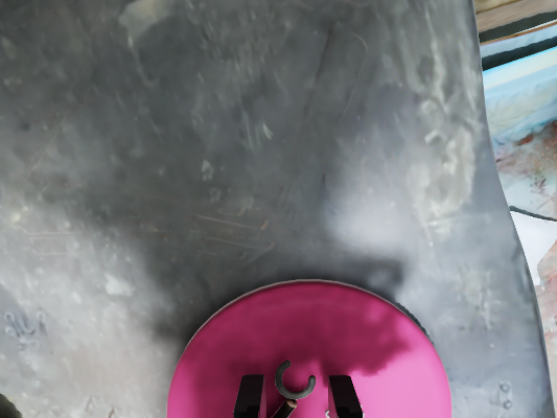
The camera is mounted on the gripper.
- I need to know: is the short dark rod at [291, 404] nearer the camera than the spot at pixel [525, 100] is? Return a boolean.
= true
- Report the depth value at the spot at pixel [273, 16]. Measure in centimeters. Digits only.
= 11.3
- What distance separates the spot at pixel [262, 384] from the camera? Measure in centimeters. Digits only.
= 10.8
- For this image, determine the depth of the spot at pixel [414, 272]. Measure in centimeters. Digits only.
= 12.7
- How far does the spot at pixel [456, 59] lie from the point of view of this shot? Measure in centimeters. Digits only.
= 11.4
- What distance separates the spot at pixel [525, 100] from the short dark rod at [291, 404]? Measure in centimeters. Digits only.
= 22.0
